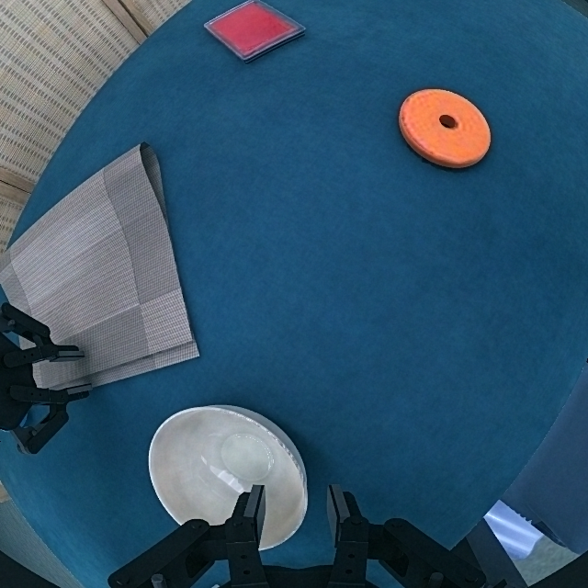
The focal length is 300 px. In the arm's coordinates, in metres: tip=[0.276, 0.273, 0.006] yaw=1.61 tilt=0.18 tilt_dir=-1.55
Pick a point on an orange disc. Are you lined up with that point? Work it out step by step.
Orange disc: pixel (466, 151)
Spot straight below the gripper: (303, 483)
Gap right in the image ≈ 0.136 m
Gap up in the image ≈ 0.247 m
Image right, in the arm's axes = (cos(yaw), sin(yaw)) = (cos(1.61), sin(1.61)) = (-0.039, 0.999)
Image up, in the arm's axes = (-sin(yaw), cos(yaw)) = (-0.999, -0.039)
Move = gap right · image right + gap up · image up = 0.136 · (-0.039, 0.999) + 0.247 · (-0.999, -0.039) = (-0.252, 0.126) m
Target = tip + move = (0.276, 0.273) + (-0.252, 0.126) = (0.024, 0.399) m
Distance to move = √((-0.252)² + 0.126²) = 0.282 m
Lined up (within 0.02 m)? 0.282 ≥ 0.02, so no
